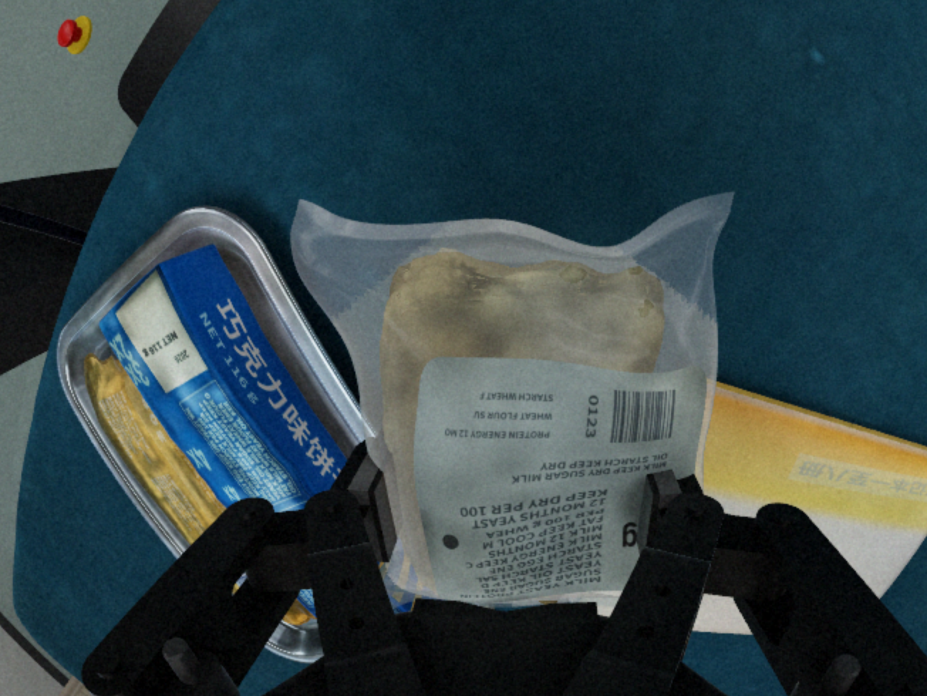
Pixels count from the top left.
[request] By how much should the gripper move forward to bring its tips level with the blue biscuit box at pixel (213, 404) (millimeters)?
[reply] approximately 32 mm
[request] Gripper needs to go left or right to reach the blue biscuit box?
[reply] left
